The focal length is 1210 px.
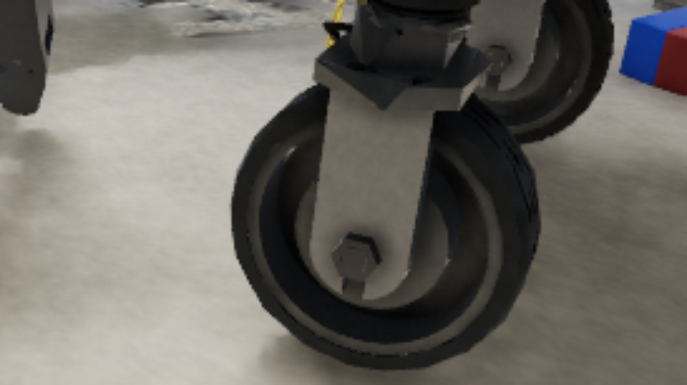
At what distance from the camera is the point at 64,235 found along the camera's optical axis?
2.232ft

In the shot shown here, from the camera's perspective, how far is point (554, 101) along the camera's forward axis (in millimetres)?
862

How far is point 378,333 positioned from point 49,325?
0.164 metres

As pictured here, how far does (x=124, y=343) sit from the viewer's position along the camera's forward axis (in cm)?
58.5

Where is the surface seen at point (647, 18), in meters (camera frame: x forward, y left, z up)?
(1.078, -0.259, 0.149)

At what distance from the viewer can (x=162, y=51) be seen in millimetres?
1006

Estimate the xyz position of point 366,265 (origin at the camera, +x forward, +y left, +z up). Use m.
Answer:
(0.524, -0.009, -0.031)

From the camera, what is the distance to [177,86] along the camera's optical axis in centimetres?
93.1

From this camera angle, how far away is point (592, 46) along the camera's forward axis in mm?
814

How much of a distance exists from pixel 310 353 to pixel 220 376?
5.2 cm

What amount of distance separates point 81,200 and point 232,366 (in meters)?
0.197

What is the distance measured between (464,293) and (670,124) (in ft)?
1.558

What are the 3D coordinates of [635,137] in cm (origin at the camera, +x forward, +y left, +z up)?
(95.1, -22.0, 4.2)

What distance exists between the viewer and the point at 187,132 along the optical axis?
2.783ft

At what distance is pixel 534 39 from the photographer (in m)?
0.805

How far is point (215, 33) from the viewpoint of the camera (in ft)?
3.506

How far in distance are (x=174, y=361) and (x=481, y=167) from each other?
177 mm

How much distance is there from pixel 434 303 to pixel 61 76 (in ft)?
1.493
